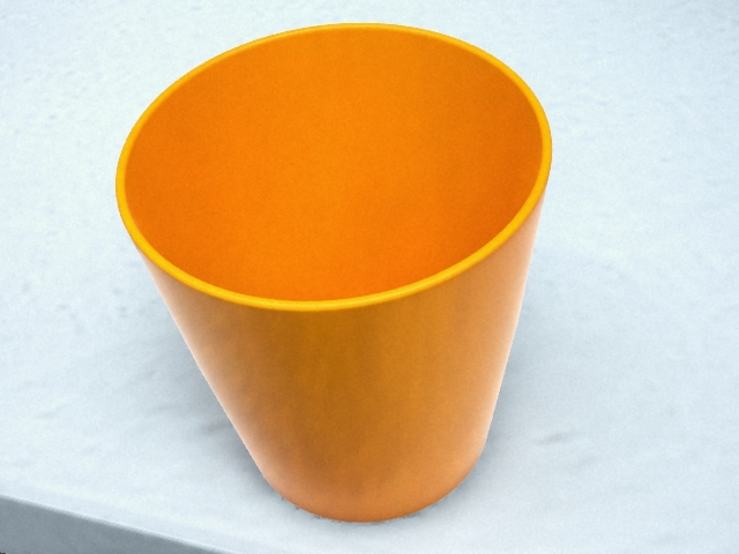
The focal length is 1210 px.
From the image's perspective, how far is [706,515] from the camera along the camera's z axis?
0.24 metres

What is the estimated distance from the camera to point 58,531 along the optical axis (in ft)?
0.86

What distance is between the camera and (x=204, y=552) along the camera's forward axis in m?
0.25

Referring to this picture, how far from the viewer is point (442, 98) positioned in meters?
0.24

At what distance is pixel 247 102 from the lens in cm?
23.7

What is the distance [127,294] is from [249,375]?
102 millimetres

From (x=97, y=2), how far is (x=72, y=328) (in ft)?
0.47

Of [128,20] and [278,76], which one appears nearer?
[278,76]

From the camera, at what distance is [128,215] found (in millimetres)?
201

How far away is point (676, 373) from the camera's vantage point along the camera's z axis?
0.27 meters

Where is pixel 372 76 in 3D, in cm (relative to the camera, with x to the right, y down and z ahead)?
(0.1, -3.9, 23.9)

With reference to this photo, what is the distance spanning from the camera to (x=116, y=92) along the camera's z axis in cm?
35.6

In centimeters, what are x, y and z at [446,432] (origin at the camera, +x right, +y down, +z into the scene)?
(1.4, 2.9, 22.5)

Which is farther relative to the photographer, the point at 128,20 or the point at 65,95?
the point at 128,20

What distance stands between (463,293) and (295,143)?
70 millimetres

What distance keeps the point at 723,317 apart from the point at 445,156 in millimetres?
81
